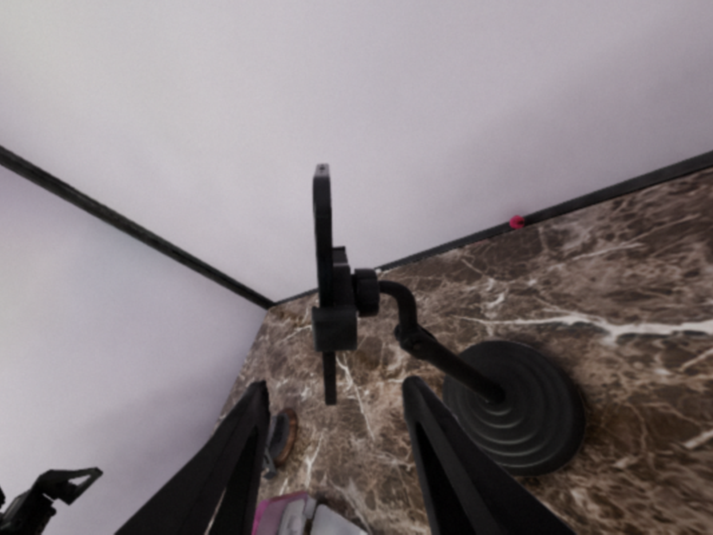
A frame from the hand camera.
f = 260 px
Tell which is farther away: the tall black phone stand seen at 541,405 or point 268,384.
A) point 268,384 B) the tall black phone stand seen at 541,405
A
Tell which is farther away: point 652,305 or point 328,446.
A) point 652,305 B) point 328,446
B
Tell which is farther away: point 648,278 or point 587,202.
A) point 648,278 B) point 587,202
B
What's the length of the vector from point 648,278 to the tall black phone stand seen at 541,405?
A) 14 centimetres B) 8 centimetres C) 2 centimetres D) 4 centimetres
A
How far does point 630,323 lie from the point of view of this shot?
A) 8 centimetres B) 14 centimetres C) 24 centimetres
C
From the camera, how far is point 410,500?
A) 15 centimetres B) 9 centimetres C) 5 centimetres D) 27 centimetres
D
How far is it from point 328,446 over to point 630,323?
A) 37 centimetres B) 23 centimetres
A
